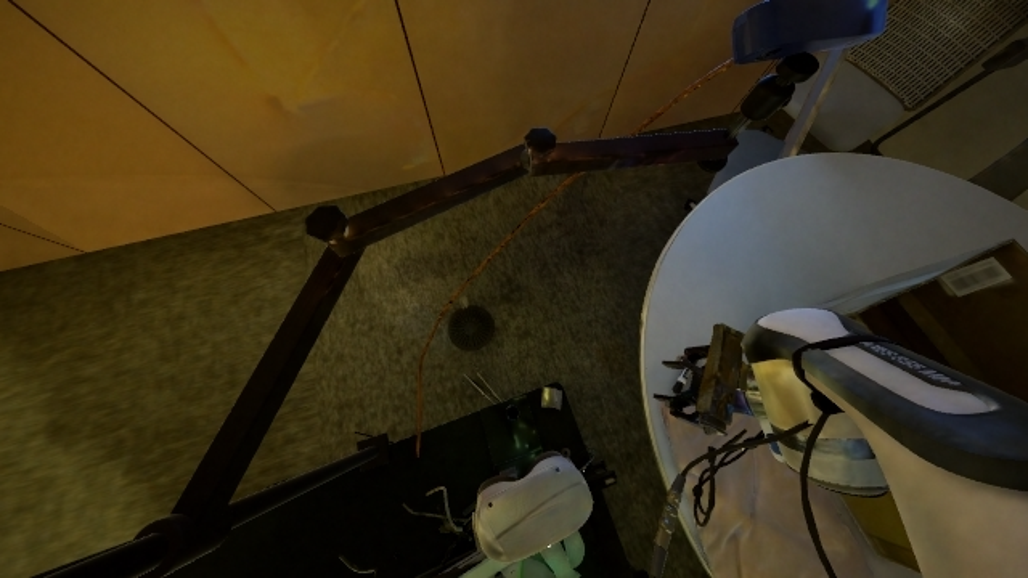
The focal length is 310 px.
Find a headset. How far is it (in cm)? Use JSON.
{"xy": [535, 511], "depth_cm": 42.0}
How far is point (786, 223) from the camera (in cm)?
85.5
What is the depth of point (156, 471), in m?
1.241
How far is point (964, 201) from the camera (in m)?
0.895
